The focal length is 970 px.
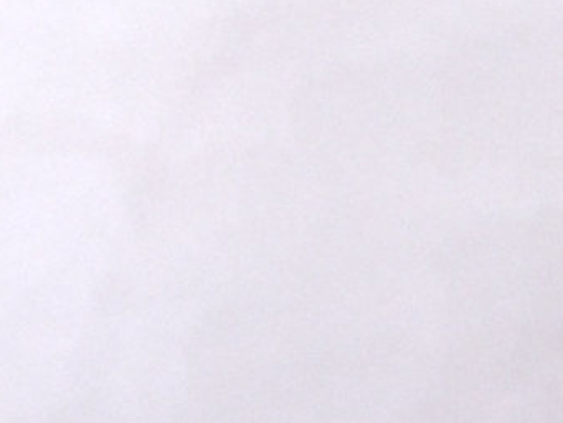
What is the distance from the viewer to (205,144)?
0.398 feet

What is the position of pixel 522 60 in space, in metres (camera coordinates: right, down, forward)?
(0.026, -0.017, 0.106)

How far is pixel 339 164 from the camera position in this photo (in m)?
0.107

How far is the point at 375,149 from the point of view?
0.106m

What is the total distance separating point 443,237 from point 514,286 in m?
0.010

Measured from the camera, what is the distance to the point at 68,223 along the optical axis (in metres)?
0.122

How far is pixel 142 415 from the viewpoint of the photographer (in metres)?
0.092

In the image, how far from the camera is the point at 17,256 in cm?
12.1

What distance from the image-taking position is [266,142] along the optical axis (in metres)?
0.116

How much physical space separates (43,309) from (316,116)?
3.9 cm

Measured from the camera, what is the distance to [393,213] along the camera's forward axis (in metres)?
0.097

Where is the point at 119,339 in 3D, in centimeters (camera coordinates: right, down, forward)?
(-1.7, 1.3, 10.1)

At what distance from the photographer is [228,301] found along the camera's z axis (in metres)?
0.098

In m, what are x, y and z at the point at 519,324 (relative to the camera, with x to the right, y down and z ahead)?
(0.020, 0.009, 0.081)
